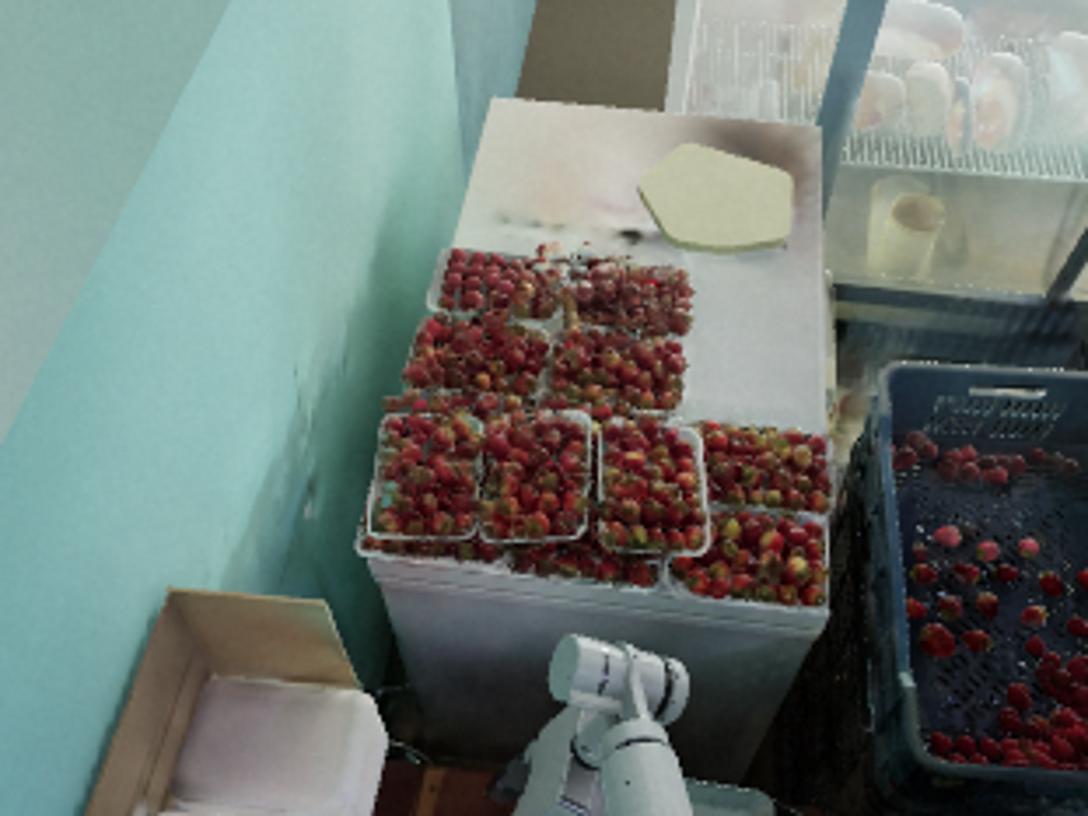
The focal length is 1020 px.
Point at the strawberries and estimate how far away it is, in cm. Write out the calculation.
Position in the image: (606, 548)
Edges: (510, 536), (670, 553)
Apparent span = sqrt((670 - 510)^2 + (553 - 536)^2) = 161 px
Physical span: about 21.3 cm
Depth = focal length * physical span / apparent span = 1020 * 21.3 / 161 = 134.9 cm
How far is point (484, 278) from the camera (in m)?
1.64
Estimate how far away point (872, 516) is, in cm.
147.4
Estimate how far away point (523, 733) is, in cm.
194.6
